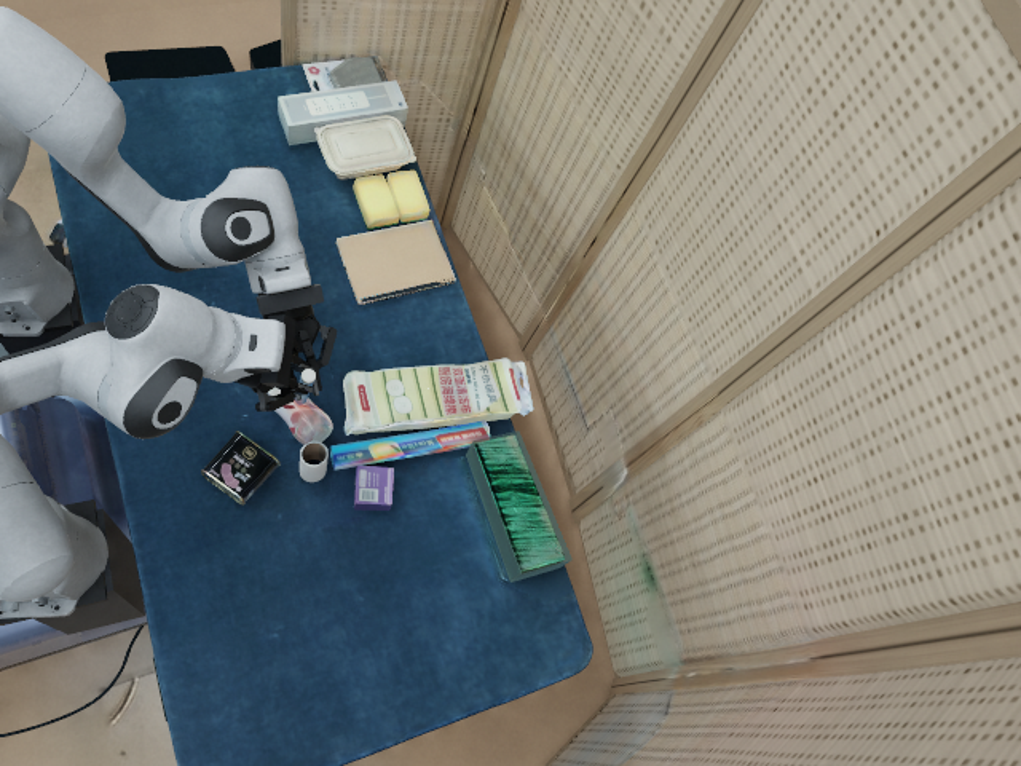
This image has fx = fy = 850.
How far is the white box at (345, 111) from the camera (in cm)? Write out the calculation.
True span ≈ 26.7 cm
Opposite edges: (281, 121), (406, 103)
Span in pixels = √((406 − 281)² + (121 − 103)²) = 126 px
Depth = focal length × true span / span in pixels = 850 × 26.7 / 126 = 180.1 cm
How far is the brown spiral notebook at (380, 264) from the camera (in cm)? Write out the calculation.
True span ≈ 20.9 cm
Opposite edges: (346, 272), (443, 250)
Span in pixels = √((443 − 346)² + (272 − 250)²) = 99 px
Depth = focal length × true span / span in pixels = 850 × 20.9 / 99 = 179.4 cm
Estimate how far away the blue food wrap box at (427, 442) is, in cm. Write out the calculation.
True span ≈ 29.4 cm
Opposite edges: (332, 458), (489, 432)
Span in pixels = √((489 − 332)² + (458 − 432)²) = 159 px
Depth = focal length × true span / span in pixels = 850 × 29.4 / 159 = 157.2 cm
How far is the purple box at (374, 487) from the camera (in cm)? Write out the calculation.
True span ≈ 7.9 cm
Opposite edges: (374, 465), (374, 510)
Span in pixels = 510 − 465 = 45 px
Depth = focal length × true span / span in pixels = 850 × 7.9 / 45 = 149.2 cm
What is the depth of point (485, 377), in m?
1.61
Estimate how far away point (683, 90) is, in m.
1.53
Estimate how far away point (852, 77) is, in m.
1.17
